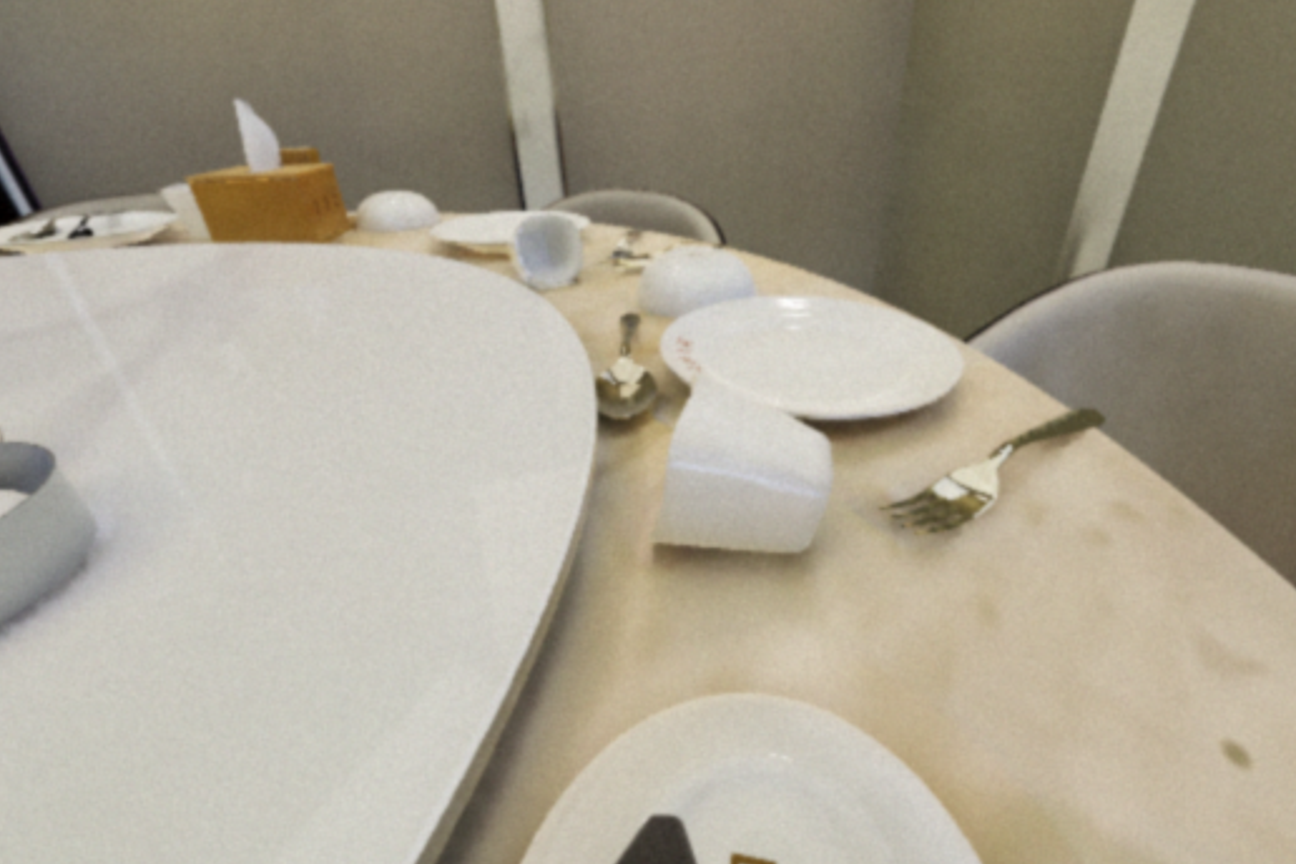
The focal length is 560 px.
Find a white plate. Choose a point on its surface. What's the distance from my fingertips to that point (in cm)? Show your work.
Where the fingertips would meet: at (665, 858), depth ~ 7.6 cm
White plate: at (752, 350), depth ~ 41.6 cm
Forward = object depth - fingertip depth = 41.6 - 7.6 = 34.0 cm
Right of the fingertips ~ 4.0 cm
Down from the fingertips ~ -9.5 cm
Total distance = sqrt(forward**2 + right**2 + down**2) = sqrt(34.0**2 + 4.0**2 + (-9.5)**2) = 35.5 cm
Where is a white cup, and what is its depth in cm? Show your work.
Position in the image: (749, 498)
Opposite edges: (668, 455), (831, 492)
Size in pixels = sqrt((831 - 668)**2 + (492 - 455)**2) = 167 px
Actual size ~ 6.6 cm
Distance from the camera = focal length * actual size / size in pixels = 560 * 6.6 / 167 = 22.1 cm
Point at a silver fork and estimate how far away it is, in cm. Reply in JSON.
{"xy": [978, 488], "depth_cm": 27.2}
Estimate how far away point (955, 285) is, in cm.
177.1
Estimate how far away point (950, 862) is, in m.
0.112
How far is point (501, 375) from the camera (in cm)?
33.2
